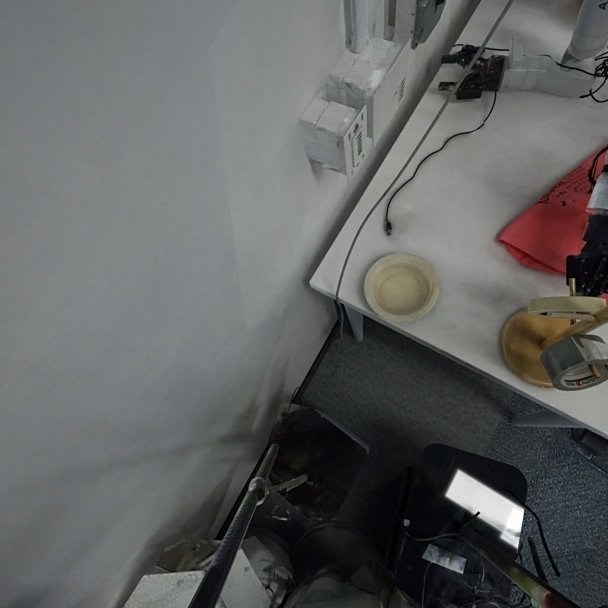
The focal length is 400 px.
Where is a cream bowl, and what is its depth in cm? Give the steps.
Location: (413, 280)
Endpoints: (363, 287), (439, 287)
Apparent size = 439 - 363 = 76 px
Actual size ≈ 15.9 cm
Distance from the camera = focal length * actual size / apparent size = 400 * 15.9 / 76 = 83.7 cm
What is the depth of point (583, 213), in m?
0.84
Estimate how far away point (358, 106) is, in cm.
65.8
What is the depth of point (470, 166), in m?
0.96
